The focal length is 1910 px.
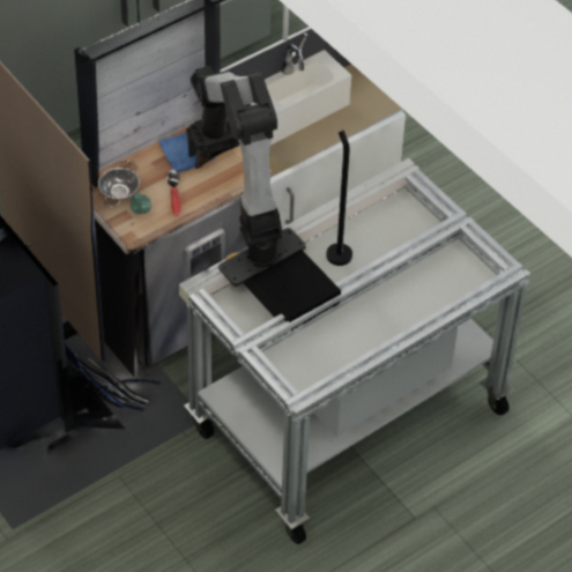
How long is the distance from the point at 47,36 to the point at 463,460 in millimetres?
1511

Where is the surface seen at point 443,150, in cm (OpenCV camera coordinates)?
(43.2, -37.1, 523.4)

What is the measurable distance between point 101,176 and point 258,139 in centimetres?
51.1

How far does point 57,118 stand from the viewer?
5.12 m

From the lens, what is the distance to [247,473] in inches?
178.89

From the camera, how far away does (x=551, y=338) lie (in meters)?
4.83

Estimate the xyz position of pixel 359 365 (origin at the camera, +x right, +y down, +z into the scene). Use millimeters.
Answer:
(160, 172, 4122)

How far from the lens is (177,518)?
4459 mm

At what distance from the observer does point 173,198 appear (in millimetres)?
4374

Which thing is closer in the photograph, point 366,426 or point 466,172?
point 366,426

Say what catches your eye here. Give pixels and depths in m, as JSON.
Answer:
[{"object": "silver container", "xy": [119, 190], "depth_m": 4.408}]

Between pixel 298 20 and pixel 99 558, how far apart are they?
188.3cm

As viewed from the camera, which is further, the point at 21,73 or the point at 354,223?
the point at 21,73

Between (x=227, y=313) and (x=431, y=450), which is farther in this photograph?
(x=431, y=450)

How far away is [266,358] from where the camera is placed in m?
4.11

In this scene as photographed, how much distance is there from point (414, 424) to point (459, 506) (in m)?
0.25

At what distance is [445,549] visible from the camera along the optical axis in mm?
4422

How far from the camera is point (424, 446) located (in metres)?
4.61
